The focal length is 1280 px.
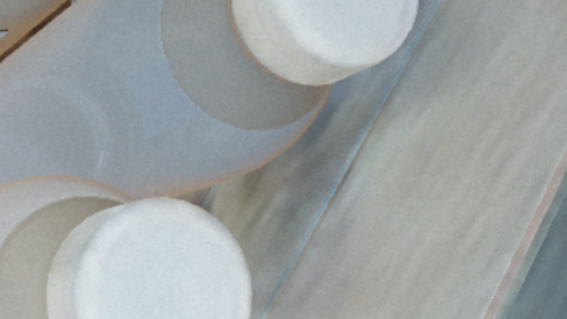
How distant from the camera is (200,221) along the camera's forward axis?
0.214m

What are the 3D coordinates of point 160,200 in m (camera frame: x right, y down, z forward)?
(-0.021, 0.007, 0.212)

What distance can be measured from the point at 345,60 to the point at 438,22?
0.203ft

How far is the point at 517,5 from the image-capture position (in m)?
0.258

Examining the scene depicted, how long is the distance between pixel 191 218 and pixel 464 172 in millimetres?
52

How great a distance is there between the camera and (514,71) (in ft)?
0.789

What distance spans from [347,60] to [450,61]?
0.043 meters

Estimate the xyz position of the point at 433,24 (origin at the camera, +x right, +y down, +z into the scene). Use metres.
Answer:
(0.034, -0.030, 0.291)

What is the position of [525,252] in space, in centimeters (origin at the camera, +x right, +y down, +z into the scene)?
(3.7, 1.4, 19.7)

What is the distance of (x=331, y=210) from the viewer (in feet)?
0.890

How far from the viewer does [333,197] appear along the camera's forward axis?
275mm

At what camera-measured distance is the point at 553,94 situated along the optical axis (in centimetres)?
22.2

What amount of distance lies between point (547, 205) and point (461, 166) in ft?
0.113

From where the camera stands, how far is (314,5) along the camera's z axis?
231 millimetres

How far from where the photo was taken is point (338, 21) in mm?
232

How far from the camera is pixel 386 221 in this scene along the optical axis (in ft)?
0.805
